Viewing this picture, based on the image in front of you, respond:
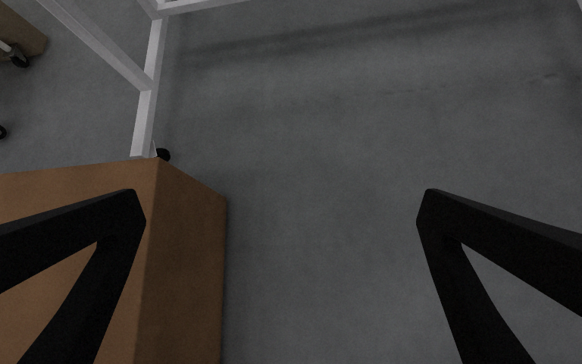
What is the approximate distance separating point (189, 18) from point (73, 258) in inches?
29.61

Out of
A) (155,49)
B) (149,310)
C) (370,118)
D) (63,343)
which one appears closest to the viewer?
(63,343)

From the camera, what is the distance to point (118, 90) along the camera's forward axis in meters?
0.79

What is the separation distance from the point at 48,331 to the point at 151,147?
639mm

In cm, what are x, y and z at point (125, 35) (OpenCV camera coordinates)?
(-51.8, -45.9, 85.5)

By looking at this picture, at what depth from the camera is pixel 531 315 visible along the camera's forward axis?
1.531 ft

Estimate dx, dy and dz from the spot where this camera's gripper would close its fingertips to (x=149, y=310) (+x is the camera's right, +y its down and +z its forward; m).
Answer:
(-0.178, 0.157, 0.263)

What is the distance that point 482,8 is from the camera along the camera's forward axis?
659 millimetres

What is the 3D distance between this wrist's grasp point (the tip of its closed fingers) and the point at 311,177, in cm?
52.4

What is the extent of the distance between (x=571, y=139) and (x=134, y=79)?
917 mm

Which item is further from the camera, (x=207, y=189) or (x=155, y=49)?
(x=155, y=49)

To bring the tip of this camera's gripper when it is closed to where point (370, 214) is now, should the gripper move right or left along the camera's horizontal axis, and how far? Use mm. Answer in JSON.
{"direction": "right", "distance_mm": 168}

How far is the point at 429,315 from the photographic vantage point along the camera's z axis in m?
0.49

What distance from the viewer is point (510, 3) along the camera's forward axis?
2.134ft

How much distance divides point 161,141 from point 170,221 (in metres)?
0.38

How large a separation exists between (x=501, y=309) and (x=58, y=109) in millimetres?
1190

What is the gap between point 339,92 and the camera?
661 millimetres

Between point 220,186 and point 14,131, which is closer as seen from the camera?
point 220,186

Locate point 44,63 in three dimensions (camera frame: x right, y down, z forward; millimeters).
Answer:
(-797, -383, 884)

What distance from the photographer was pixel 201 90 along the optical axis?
73.7 centimetres

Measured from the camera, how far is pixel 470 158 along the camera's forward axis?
56.1 cm

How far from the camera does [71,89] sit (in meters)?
0.83

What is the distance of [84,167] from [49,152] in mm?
513

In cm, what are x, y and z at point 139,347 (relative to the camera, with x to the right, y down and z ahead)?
(-18.2, 19.9, 32.9)

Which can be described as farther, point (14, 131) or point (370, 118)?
point (14, 131)

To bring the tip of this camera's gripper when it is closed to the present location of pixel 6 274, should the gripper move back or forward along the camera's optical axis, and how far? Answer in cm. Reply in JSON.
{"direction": "back", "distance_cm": 4.1}

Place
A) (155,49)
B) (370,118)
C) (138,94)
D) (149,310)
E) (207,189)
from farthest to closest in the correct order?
(138,94)
(155,49)
(370,118)
(207,189)
(149,310)
